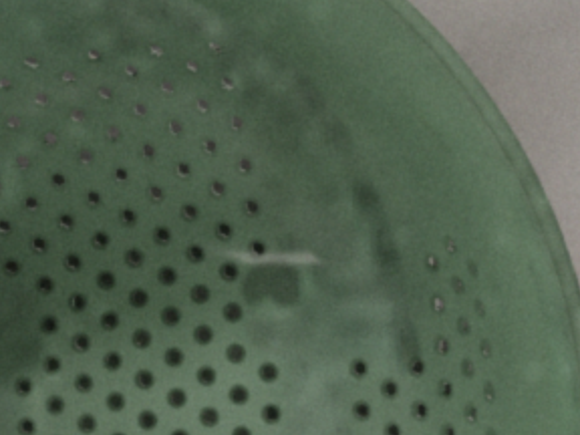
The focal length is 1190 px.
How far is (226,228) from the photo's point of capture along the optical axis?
26.8 cm

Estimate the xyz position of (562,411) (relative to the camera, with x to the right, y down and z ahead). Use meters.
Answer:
(0.041, 0.029, 0.178)

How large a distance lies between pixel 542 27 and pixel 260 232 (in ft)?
0.246

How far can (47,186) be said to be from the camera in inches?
10.28

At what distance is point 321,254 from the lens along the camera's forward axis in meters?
0.255

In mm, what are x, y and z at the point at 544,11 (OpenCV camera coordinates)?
(55, -44, 261)

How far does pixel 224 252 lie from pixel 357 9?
0.294ft

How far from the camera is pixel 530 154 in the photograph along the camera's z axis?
26.0cm

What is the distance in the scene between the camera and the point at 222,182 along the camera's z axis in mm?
256

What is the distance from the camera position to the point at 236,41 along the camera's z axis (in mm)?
236

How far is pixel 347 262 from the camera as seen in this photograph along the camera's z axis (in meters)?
0.253

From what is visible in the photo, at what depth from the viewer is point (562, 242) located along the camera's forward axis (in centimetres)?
16.2

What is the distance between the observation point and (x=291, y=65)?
23.4 centimetres

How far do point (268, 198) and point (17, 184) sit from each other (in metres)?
0.055

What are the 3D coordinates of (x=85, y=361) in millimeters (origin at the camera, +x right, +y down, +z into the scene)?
(-46, 32, 266)
